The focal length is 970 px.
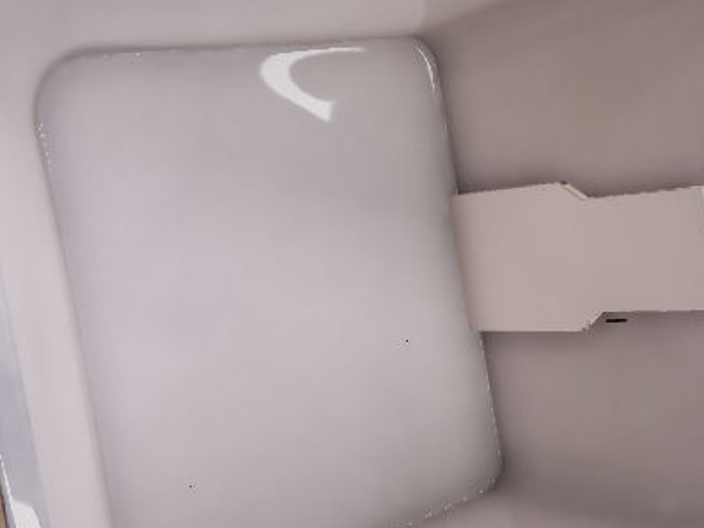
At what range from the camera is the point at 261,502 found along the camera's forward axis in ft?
0.722

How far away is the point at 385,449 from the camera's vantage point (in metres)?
0.244

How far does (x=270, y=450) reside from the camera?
0.222 metres

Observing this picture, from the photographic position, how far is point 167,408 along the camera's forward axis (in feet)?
0.674

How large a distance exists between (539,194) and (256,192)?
0.221ft

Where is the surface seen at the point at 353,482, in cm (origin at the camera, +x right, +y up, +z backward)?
(0.0, -5.3, -23.7)

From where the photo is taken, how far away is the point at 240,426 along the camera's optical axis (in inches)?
8.55

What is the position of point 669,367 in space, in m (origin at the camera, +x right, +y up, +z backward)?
(0.068, -0.023, -0.228)

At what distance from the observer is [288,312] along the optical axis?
0.227m

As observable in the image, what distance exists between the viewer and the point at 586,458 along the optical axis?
0.249 m

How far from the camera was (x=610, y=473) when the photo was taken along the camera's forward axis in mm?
244

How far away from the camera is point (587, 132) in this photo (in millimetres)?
231

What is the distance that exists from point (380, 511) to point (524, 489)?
40 mm

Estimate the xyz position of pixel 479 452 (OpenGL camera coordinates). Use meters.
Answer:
(0.032, -0.049, -0.265)

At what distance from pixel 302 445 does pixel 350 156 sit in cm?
7.1

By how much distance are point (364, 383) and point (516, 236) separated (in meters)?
0.052
